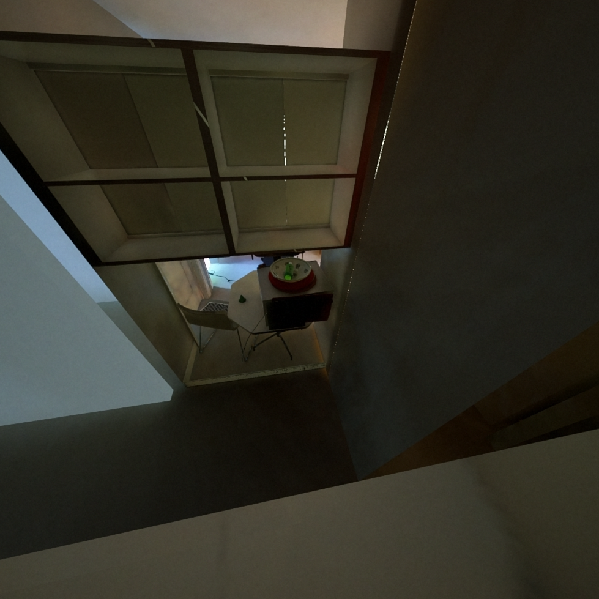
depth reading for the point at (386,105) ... 75.9 cm
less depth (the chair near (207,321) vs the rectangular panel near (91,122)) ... the rectangular panel
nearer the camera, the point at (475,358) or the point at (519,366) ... the point at (519,366)
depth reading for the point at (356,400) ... 138.0 cm
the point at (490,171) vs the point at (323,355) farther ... the point at (323,355)
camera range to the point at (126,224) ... 120.3 cm
